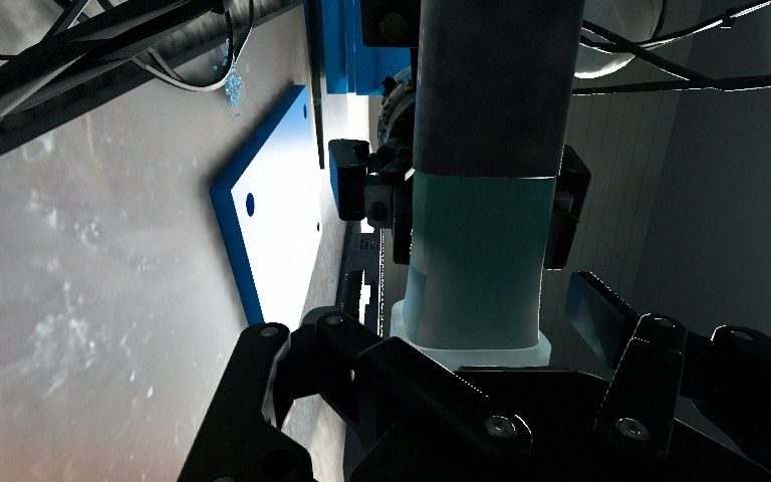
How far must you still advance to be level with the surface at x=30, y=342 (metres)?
~0.015 m
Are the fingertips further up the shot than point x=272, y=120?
nope
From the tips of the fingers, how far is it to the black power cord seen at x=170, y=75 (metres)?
~0.313 m
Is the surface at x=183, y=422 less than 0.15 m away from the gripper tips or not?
nope
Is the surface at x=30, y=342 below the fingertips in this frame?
yep
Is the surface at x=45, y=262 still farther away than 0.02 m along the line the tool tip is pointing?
yep
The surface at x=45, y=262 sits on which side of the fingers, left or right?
left
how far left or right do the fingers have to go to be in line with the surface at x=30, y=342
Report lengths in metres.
left: 0.225 m
